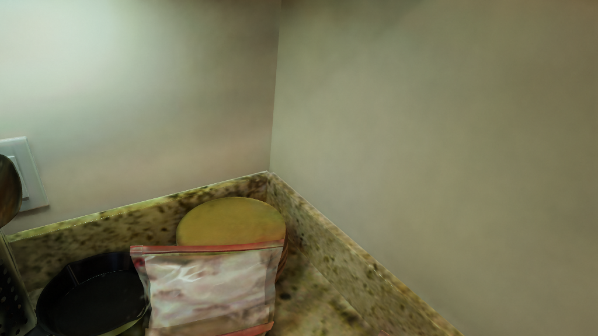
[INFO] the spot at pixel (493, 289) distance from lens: 36.9 centimetres
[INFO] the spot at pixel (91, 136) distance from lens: 49.9 centimetres
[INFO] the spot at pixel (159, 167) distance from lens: 58.1 centimetres
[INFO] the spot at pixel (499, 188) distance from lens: 34.3 centimetres
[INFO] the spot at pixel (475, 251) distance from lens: 37.8 centimetres
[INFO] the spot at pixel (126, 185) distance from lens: 56.2 centimetres
